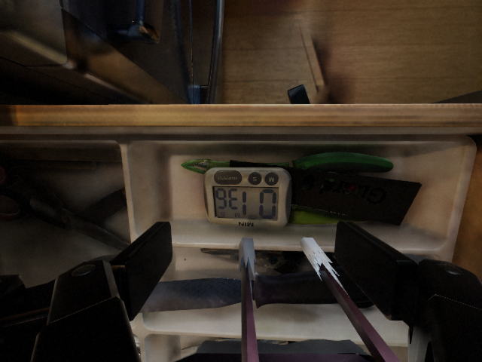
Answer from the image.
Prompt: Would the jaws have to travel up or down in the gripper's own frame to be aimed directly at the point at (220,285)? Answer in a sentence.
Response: In the gripper frame, the vertical direction toward the point at (220,285) is down.

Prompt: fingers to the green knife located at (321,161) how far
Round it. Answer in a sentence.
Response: From the end effector fingertips to the green knife located at (321,161) it is 11cm.

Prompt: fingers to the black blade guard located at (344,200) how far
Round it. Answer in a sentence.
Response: From the end effector fingertips to the black blade guard located at (344,200) it is 12cm.

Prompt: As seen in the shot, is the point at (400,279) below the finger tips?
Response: Yes.

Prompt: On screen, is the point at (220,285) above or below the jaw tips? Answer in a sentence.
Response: The point at (220,285) appears below the jaw tips in the photo.

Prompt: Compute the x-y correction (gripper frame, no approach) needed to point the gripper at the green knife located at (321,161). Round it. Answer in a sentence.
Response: To center the green knife located at (321,161) on the tool axis, the gripper moves 7cm to the right and 4cm up.

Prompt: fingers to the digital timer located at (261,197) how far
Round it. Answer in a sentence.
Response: From the end effector fingertips to the digital timer located at (261,197) it is 7cm.

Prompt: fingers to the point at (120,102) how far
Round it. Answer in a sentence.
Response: From the end effector fingertips to the point at (120,102) it is 23cm.

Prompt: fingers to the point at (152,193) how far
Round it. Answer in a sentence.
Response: From the end effector fingertips to the point at (152,193) it is 13cm.

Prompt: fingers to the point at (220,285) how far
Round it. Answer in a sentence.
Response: From the end effector fingertips to the point at (220,285) it is 10cm.

